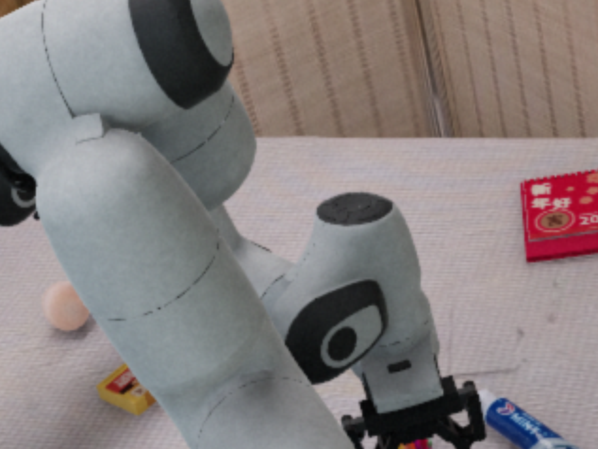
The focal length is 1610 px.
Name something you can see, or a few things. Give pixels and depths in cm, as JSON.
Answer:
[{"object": "toothpaste tube", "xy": [506, 417], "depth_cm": 168.5}]

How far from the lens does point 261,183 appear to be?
225.0 centimetres

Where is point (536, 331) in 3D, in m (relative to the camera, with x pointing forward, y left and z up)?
(1.848, -0.272, -0.122)

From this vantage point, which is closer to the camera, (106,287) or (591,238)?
(106,287)

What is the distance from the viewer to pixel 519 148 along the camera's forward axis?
2.18m

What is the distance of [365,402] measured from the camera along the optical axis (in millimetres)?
1490

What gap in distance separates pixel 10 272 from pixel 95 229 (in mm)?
1162

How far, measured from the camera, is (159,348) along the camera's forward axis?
44.43 inches

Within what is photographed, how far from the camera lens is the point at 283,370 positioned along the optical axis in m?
1.25

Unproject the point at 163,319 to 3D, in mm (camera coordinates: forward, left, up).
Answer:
(1113, 94, -66)

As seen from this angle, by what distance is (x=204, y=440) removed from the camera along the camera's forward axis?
4.029 ft

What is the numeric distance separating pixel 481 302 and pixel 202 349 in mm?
831

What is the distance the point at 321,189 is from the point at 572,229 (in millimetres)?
384

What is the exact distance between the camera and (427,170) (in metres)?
2.18

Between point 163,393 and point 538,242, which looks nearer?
point 163,393

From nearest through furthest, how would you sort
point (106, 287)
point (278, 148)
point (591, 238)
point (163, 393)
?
point (106, 287) → point (163, 393) → point (591, 238) → point (278, 148)

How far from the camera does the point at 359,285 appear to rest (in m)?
1.42

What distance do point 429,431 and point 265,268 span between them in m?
0.26
